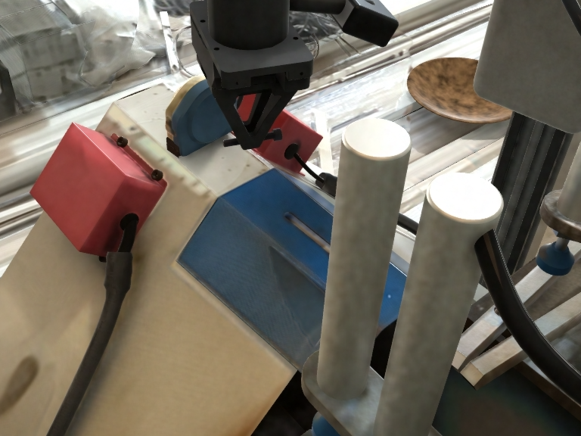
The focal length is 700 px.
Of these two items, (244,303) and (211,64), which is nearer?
(211,64)

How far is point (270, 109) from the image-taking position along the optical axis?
53.2 cm

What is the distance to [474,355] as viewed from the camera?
0.55m

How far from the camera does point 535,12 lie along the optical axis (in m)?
0.88

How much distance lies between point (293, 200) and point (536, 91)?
50.2 centimetres

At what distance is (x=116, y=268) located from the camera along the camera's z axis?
59.4 cm

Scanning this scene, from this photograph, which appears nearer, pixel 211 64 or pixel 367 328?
pixel 367 328

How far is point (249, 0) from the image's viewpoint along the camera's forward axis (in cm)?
45.3

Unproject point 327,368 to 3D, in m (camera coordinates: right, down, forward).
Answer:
(0.019, 0.075, 0.349)

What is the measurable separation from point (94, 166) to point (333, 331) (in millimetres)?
347

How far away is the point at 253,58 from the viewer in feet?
1.54

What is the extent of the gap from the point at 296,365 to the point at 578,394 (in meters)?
0.30

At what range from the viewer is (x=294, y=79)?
477mm

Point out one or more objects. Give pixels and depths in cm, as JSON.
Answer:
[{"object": "hose", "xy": [548, 359], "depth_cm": 23.1}]

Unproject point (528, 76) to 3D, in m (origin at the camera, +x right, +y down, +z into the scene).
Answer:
(0.316, -0.189, 0.931)

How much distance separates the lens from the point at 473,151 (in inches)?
89.72

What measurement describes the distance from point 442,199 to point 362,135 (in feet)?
0.14

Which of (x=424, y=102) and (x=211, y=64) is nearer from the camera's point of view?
(x=211, y=64)
